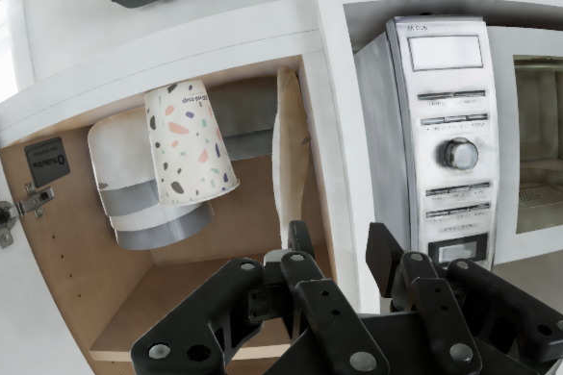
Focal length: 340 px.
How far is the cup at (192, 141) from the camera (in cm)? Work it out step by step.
Actual size ~ 6.9 cm
Endpoints: (152, 152), (221, 134)
Size in the image = sqrt((221 - 152)**2 + (152 - 134)**2) = 71 px
Depth = focal length * actual size / size in the image = 340 * 6.9 / 71 = 33.0 cm
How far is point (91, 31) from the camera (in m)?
0.57
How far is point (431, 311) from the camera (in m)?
0.08
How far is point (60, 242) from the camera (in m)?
0.41
